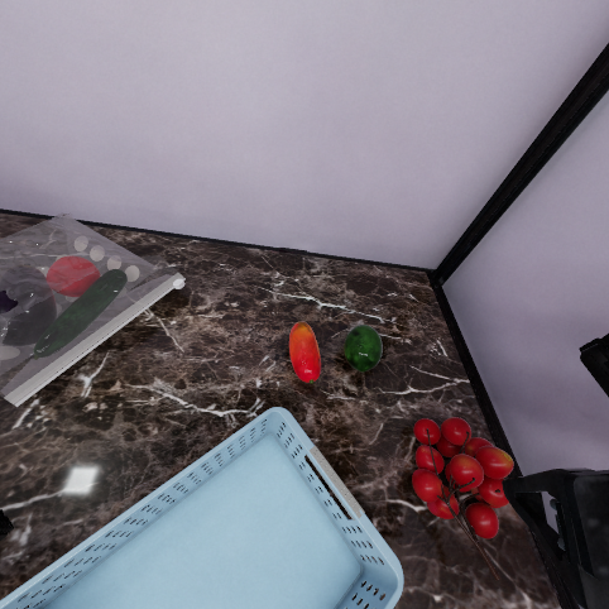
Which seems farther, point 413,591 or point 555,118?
point 555,118

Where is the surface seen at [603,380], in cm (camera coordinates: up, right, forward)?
(-5.0, 19.2, 16.3)

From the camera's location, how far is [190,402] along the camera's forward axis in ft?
1.253

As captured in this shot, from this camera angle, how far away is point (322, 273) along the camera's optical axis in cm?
60.5

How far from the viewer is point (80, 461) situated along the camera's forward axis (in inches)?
12.51

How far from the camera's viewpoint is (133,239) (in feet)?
1.875

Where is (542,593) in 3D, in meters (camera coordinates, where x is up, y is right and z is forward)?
(-0.360, 0.296, 0.303)

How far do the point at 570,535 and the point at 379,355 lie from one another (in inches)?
11.72

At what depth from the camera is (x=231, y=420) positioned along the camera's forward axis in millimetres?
376

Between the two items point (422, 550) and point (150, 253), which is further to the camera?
point (150, 253)

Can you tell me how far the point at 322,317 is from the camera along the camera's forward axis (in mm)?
524

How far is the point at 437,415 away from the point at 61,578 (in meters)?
0.489

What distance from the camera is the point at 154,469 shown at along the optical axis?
1.064 ft

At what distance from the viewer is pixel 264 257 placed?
1.990 ft

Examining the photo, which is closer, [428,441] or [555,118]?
[428,441]

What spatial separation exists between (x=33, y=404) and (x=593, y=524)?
1.812 ft

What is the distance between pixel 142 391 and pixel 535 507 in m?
0.448
